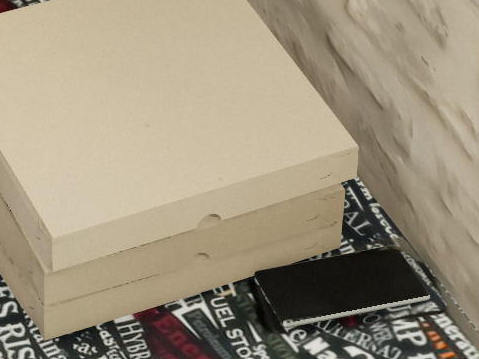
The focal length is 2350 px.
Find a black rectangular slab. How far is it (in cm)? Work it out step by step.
Pixel: (289, 283)
Edge pixels: (268, 300), (414, 272)
Span in pixels = √((414 - 268)² + (300 - 272)²) = 149 px
True span ≈ 15.9 cm
Distance = focal length · true span / span in pixels = 2350 · 15.9 / 149 = 250.8 cm
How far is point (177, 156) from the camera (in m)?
2.34
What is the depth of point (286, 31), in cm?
262.2
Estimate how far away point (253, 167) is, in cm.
233.6
